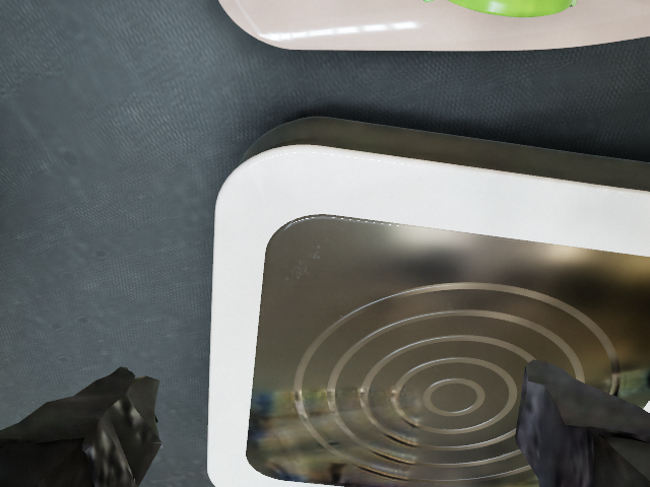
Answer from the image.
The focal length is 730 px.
Between the spot at pixel x=104, y=227 and the spot at pixel x=335, y=253, which is further from where the shot was taken?
The spot at pixel x=104, y=227

The spot at pixel x=381, y=483 — depth (millimeters)?
242 millimetres

How much more depth does the spot at pixel x=34, y=257 have than the spot at pixel x=262, y=5 (millimeters)?
70 millimetres

distance from camera to the spot at pixel x=342, y=257 (millimeters)?
175 millimetres

How far back from the lens is the spot at pixel x=528, y=443 (millimeters)?
123 millimetres

Tell me the distance between the spot at pixel x=381, y=483 and the spot at pixel x=262, y=5. I need it in millimeters.
160 millimetres

how far away is the spot at pixel x=342, y=257 from the spot at pixel x=104, y=227
I need it in millimeters.
82 millimetres

